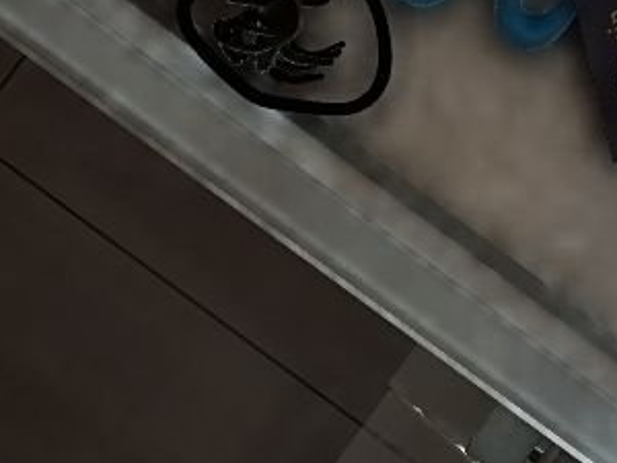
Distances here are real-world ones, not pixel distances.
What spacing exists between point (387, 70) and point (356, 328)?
0.64m

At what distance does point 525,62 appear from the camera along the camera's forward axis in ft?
1.39

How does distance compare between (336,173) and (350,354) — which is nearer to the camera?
(336,173)

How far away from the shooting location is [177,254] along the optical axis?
1042mm

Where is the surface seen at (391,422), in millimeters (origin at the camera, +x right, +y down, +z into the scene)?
(35, 81, 643)

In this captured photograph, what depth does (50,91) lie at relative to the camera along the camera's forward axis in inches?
40.89

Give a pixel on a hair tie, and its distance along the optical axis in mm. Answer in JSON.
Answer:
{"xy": [383, 56], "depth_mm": 415}

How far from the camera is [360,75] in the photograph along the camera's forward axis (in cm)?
42.3

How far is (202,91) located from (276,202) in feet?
0.11

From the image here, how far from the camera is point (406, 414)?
625mm

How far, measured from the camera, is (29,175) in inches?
40.84

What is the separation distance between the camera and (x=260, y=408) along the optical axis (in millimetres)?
1043

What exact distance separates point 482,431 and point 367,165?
0.359 feet

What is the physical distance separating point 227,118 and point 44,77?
2.321 ft

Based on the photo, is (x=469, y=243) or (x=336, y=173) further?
(x=469, y=243)

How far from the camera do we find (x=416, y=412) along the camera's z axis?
0.61 metres

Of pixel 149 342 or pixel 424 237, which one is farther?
pixel 149 342

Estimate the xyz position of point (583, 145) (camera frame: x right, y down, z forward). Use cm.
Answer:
(7.7, -2.4, 42.5)
